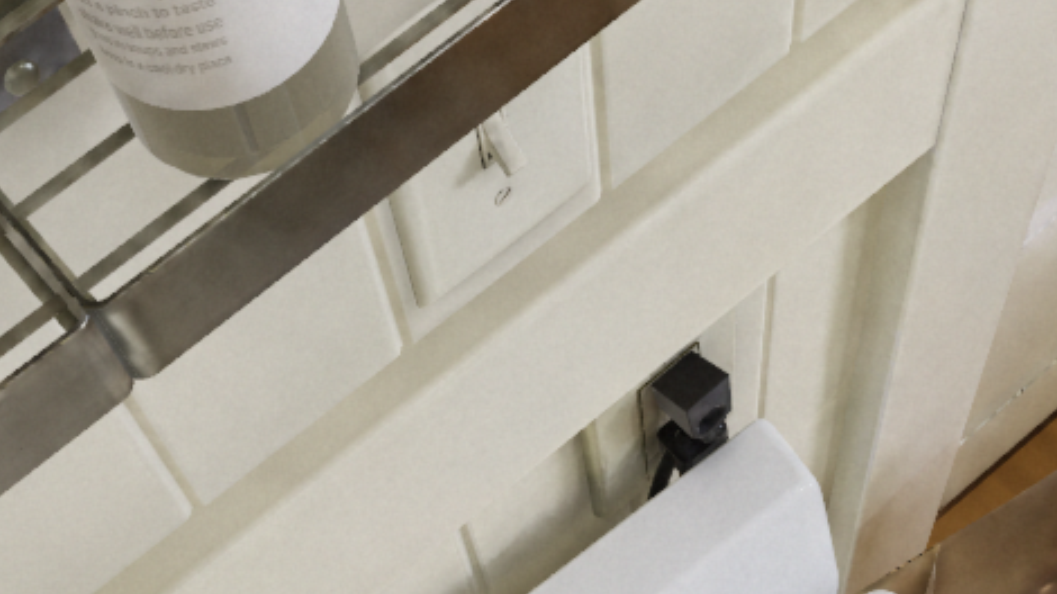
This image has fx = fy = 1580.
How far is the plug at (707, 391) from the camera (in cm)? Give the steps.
Physical size ≈ 2.9 cm
Opposite edges: (676, 423), (726, 373)
Size in the image = √((726 - 676)² + (423 - 373)²) = 71 px
Depth = focal length × physical size / size in the image = 1580 × 2.9 / 71 = 64.5 cm
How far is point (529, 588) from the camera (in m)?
0.72
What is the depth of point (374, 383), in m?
0.49
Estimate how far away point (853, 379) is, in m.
0.81
